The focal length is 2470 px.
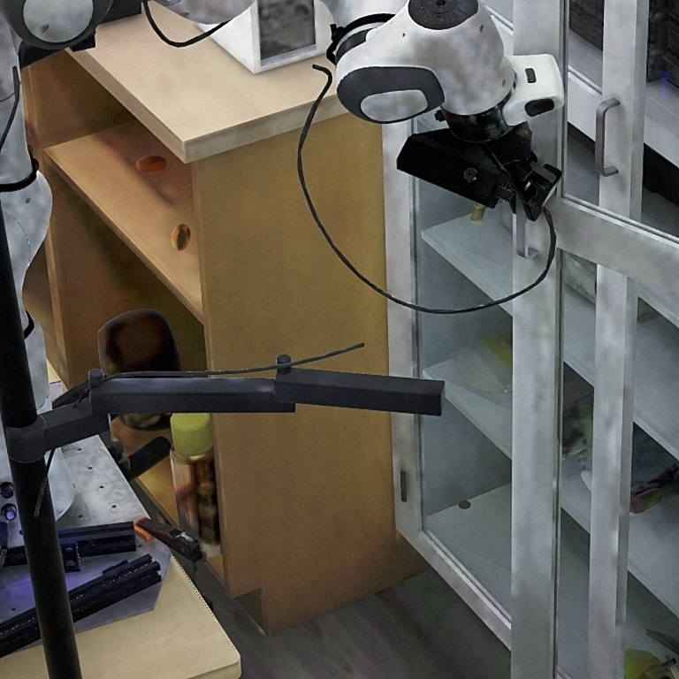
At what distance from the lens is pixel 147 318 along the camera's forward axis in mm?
4118

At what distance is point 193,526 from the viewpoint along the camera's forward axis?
391.3 centimetres

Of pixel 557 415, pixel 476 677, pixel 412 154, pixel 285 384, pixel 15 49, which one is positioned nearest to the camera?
pixel 285 384

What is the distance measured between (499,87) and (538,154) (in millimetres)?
190

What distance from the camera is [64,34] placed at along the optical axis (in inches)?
93.42

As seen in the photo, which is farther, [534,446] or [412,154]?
[534,446]

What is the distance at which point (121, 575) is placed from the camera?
8.792 ft

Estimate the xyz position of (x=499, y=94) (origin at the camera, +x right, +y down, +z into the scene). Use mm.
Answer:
(168, -258, 2605)

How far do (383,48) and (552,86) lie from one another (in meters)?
0.197

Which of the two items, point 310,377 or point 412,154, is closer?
point 310,377

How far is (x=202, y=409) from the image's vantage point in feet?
7.669

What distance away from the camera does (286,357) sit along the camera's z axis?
231.2cm

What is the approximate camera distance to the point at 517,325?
2.934 m

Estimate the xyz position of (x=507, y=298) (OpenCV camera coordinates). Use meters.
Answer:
(0.181, -0.044, 2.657)

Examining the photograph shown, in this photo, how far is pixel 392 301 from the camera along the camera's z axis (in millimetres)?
3693

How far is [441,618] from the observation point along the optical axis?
4.000m

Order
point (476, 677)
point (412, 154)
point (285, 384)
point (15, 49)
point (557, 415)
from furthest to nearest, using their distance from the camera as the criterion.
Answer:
point (476, 677) → point (557, 415) → point (412, 154) → point (15, 49) → point (285, 384)

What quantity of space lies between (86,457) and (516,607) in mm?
635

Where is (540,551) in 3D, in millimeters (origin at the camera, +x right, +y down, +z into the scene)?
(252, 265, 3098)

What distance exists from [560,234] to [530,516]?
0.434 meters

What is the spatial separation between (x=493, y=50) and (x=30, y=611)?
2.515 ft

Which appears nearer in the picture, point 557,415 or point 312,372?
point 312,372

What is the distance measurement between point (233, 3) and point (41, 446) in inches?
19.30
